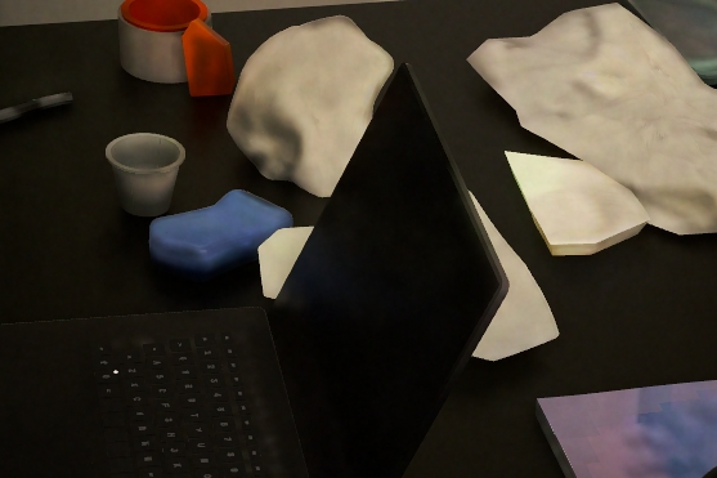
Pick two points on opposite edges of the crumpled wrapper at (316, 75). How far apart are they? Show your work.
Real size ≈ 14.9 cm
Edges: (264, 175), (348, 16)
Size in the image = √((348 − 264)² + (175 − 16)²) = 180 px
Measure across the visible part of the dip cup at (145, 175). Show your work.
Real size ≈ 7.1 cm
Edges: (145, 133), (145, 216)
Size in the image = 216 − 133 = 83 px
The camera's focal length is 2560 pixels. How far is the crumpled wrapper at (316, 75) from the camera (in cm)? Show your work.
Distance = focal length × real size ÷ size in the image = 2560 × 14.9 ÷ 180 = 211.9 cm
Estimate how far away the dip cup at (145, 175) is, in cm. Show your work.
Distance = focal length × real size ÷ size in the image = 2560 × 7.1 ÷ 83 = 219.0 cm
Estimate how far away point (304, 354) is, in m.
1.823
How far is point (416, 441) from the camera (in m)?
1.606
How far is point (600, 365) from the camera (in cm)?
191.7
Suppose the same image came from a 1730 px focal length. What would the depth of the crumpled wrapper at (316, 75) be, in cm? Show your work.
Distance = focal length × real size ÷ size in the image = 1730 × 14.9 ÷ 180 = 143.2 cm
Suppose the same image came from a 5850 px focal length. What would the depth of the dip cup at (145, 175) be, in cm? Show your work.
Distance = focal length × real size ÷ size in the image = 5850 × 7.1 ÷ 83 = 500.4 cm
